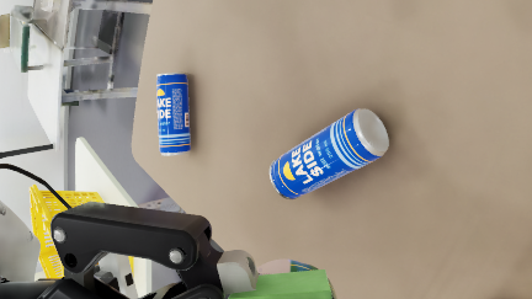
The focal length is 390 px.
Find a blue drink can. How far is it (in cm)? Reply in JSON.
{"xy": [360, 148], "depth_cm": 35.7}
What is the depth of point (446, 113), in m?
0.343
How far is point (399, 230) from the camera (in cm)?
40.0
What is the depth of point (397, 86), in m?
0.372
